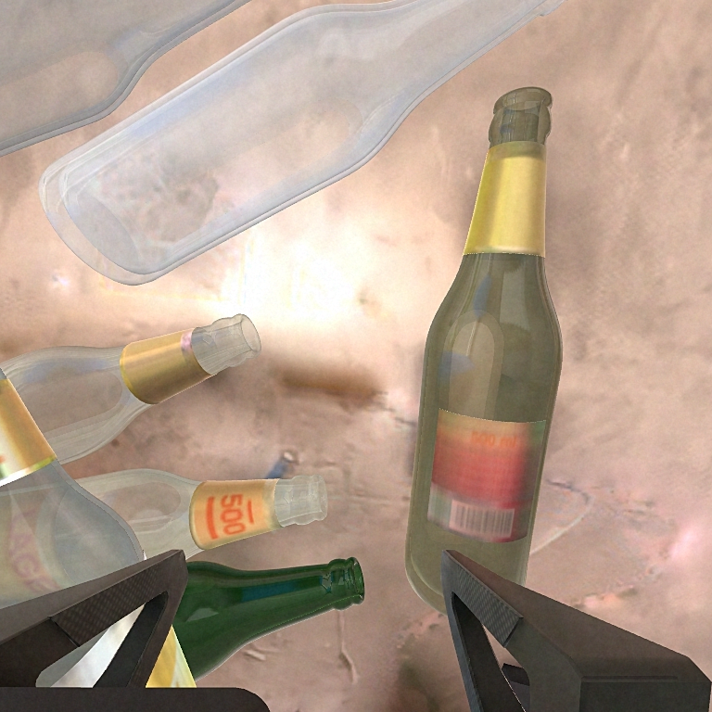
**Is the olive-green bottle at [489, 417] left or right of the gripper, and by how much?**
81 millimetres right

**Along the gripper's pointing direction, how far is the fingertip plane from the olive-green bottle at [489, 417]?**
47 millimetres

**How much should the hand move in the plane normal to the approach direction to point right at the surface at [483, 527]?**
81 millimetres right, then 15 millimetres down

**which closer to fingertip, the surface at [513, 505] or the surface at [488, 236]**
the surface at [513, 505]

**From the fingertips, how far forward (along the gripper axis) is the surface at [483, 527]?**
51 millimetres

